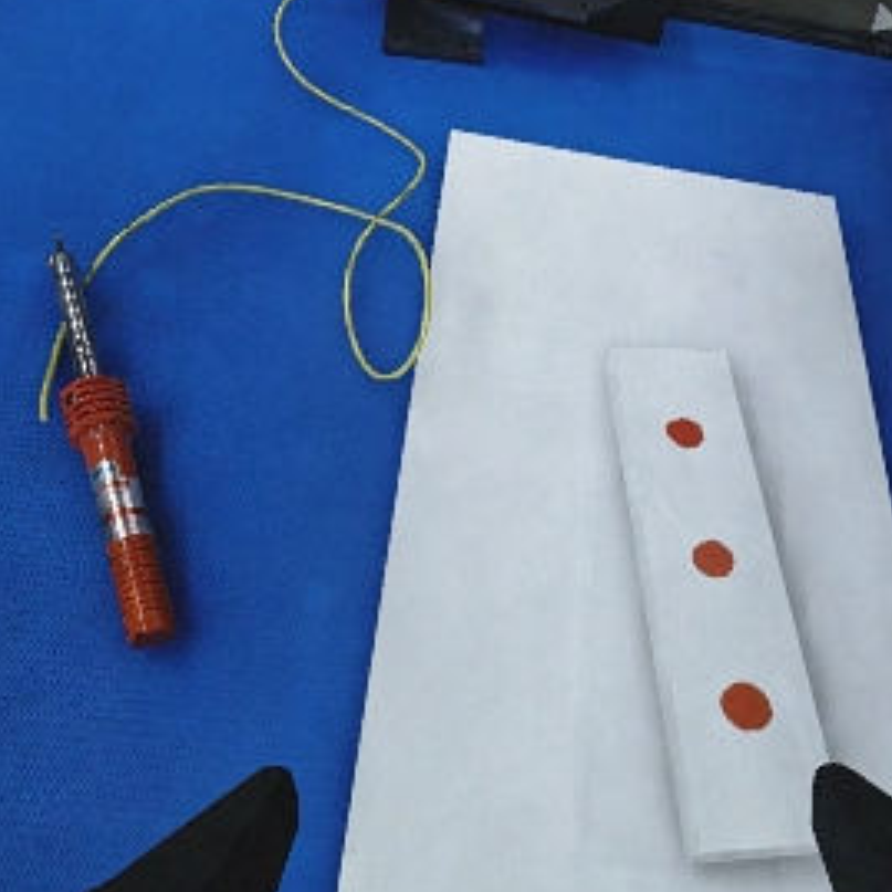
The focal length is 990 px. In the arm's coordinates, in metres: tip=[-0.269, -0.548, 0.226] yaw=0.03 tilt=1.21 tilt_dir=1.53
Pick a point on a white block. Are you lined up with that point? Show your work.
White block: at (701, 472)
Going straight down, the gripper lands: below the picture
Gap right in the picture ≈ 0.099 m
Gap up in the picture ≈ 0.187 m
Picture right, in the arm's axes = (cos(yaw), sin(yaw)) = (cos(0.03), sin(0.03)) = (1.000, 0.030)
Picture up, in the arm's axes = (-sin(yaw), cos(yaw)) = (-0.030, 1.000)
Move = gap right × picture right + gap up × picture up = 0.099 × (1.000, 0.030) + 0.187 × (-0.030, 1.000) = (0.093, 0.190) m
New position = tip + move = (-0.269, -0.548) + (0.093, 0.190) = (-0.176, -0.358) m
Length of the move = √(0.093² + 0.190²) = 0.212 m
Lined up (within 0.02 m)? 0.212 ≥ 0.02, so no
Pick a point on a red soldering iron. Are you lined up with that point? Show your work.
Red soldering iron: at (107, 419)
Going straight down, the gripper lands: below the picture
Gap right in the picture ≈ -0.141 m
Gap up in the picture ≈ 0.185 m
Picture right, in the arm's axes = (cos(yaw), sin(yaw)) = (cos(0.03), sin(0.03)) = (1.000, 0.030)
Picture up, in the arm's axes = (-sin(yaw), cos(yaw)) = (-0.030, 1.000)
Move = gap right × picture right + gap up × picture up = -0.141 × (1.000, 0.030) + 0.185 × (-0.030, 1.000) = (-0.147, 0.181) m
New position = tip + move = (-0.269, -0.548) + (-0.147, 0.181) = (-0.416, -0.367) m
Length of the move = √((-0.147)² + 0.181²) = 0.233 m
Lined up (within 0.02 m)? 0.233 ≥ 0.02, so no
